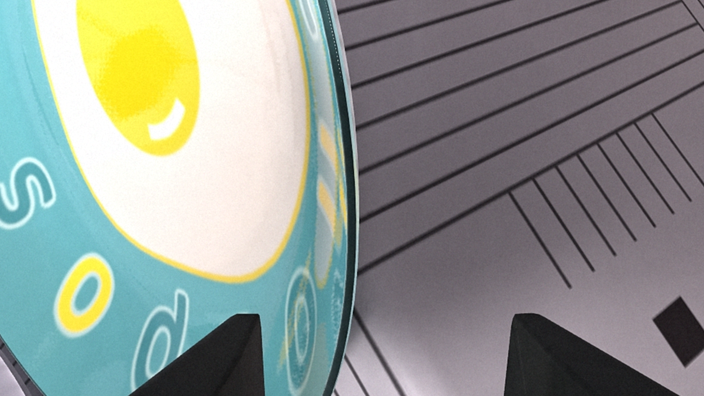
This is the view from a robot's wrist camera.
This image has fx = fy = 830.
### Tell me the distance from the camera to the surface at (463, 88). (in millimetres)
about 223 mm

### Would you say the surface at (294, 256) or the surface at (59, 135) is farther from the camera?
the surface at (59, 135)

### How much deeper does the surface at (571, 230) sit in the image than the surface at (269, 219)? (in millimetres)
about 43 mm

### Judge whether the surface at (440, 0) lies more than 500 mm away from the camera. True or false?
false

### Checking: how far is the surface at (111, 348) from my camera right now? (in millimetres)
about 228 mm

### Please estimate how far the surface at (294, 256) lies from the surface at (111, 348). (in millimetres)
about 85 mm

